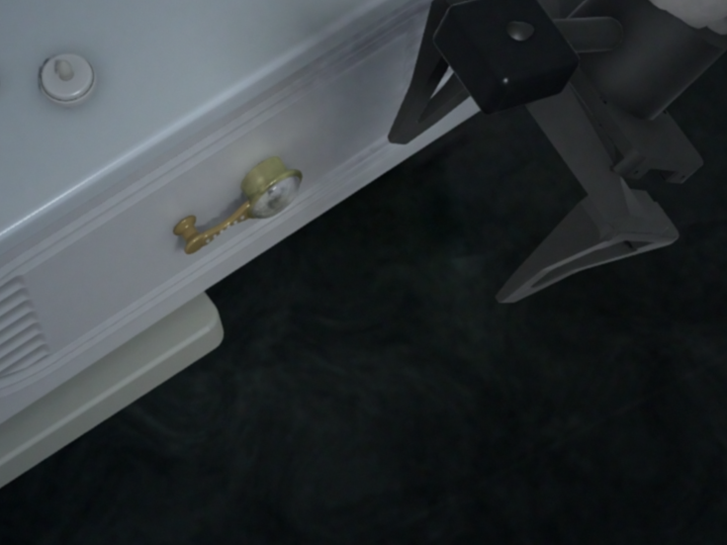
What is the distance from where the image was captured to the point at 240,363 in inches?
58.23

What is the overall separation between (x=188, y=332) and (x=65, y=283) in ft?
0.547

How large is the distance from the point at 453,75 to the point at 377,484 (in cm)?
59.0

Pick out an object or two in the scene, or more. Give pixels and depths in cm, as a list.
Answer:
- knobbed off-white disc (72,89): 104.3 cm

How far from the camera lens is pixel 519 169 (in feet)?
5.057

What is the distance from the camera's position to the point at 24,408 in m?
1.326

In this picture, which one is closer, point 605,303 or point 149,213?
point 149,213

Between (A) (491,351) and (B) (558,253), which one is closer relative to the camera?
(B) (558,253)

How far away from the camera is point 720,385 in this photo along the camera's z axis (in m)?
1.470

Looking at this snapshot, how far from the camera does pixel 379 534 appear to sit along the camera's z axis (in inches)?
56.16

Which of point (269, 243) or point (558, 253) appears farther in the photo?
point (269, 243)

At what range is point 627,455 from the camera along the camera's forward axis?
57.04 inches

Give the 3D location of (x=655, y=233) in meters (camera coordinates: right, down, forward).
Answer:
(0.124, -0.016, 0.841)

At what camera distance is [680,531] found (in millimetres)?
1426

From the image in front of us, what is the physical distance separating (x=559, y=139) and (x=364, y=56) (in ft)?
1.302

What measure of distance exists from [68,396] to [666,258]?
475 mm

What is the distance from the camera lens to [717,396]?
1467 millimetres

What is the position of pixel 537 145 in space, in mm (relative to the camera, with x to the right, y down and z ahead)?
(136, -99, 1549)
